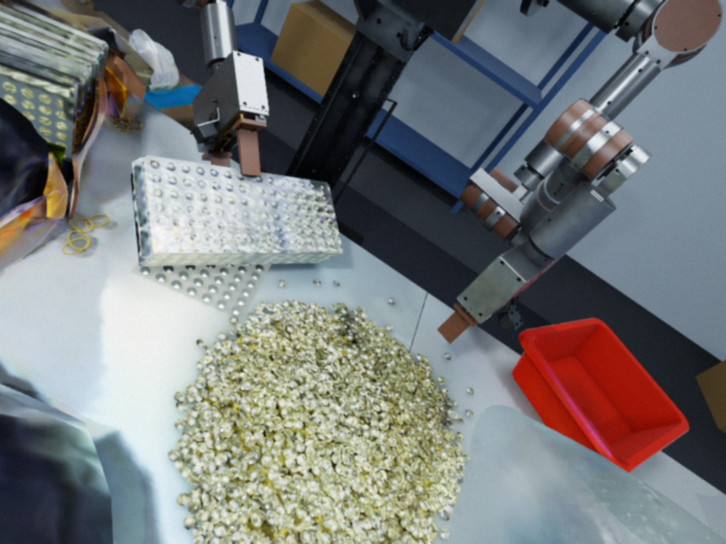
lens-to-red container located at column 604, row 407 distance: 35.0 inches.
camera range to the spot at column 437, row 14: 31.2 inches.
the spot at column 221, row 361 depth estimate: 21.4 inches.
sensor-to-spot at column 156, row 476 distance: 16.8 inches.
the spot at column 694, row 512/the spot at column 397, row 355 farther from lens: The spot at column 694, row 512.
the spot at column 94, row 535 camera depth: 12.8 inches.
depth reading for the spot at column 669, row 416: 33.5 inches.
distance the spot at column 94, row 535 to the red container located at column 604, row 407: 33.9 inches.
